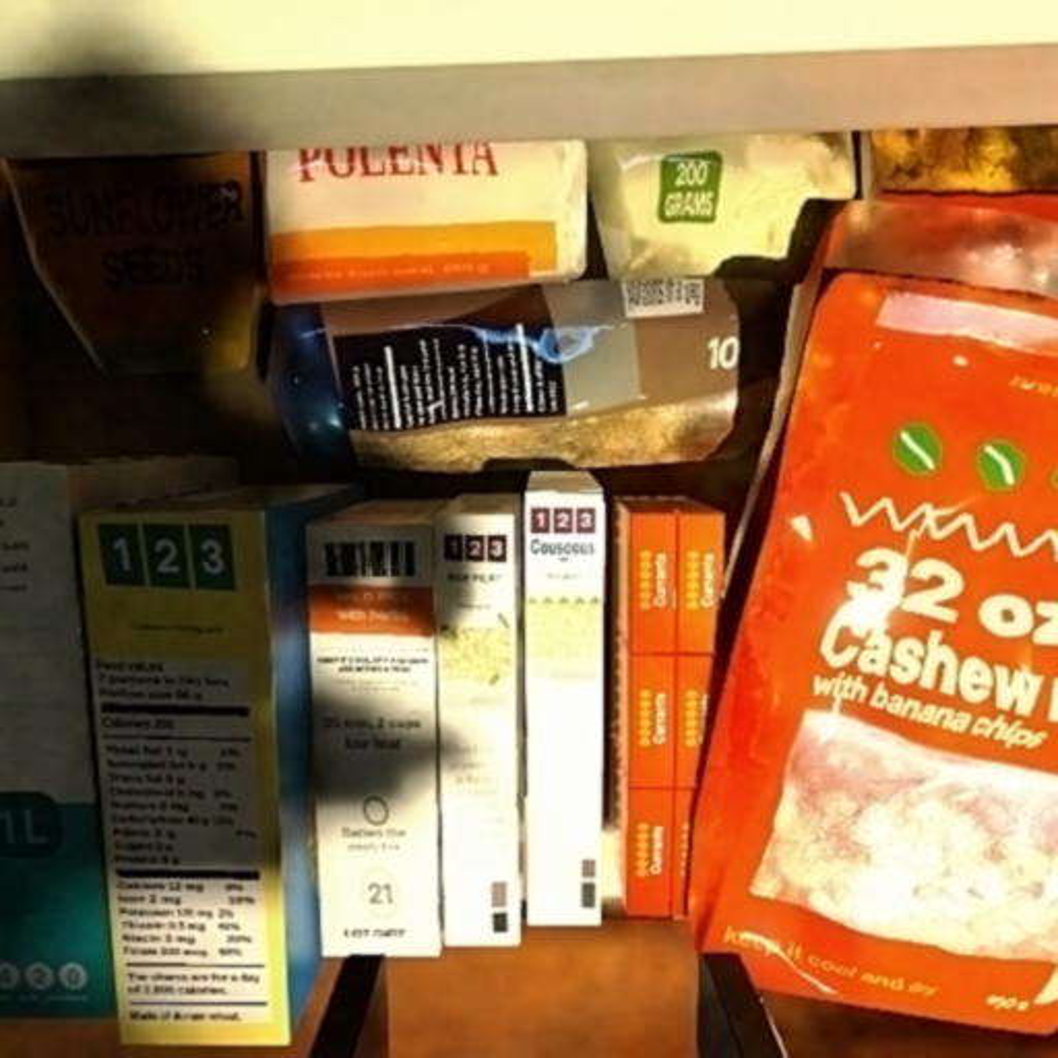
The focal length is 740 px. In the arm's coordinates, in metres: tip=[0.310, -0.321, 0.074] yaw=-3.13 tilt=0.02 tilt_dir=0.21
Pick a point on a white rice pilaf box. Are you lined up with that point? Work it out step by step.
White rice pilaf box: pixel (488, 550)
Going straight down, the gripper lands at: (544, 703)
Gap right in the picture ≈ -0.019 m
Gap up in the picture ≈ 0.055 m
Picture right, in the arm's axes = (cos(yaw), sin(yaw)) = (cos(-3.13), sin(-3.13)) = (-1.000, -0.012)
Picture up, in the arm's axes = (-sin(yaw), cos(yaw)) = (0.012, -1.000)
Move = gap right * picture right + gap up * picture up = -0.019 * (-1.000, -0.012) + 0.055 * (0.012, -1.000) = (0.020, -0.055) m
Target = tip + move = (0.310, -0.321) + (0.020, -0.055) = (0.330, -0.376) m
Distance to move = sqrt(0.020^2 + (-0.055)^2) = 0.059 m
Lined up (within 0.02 m)? 0.059 >= 0.02, so no
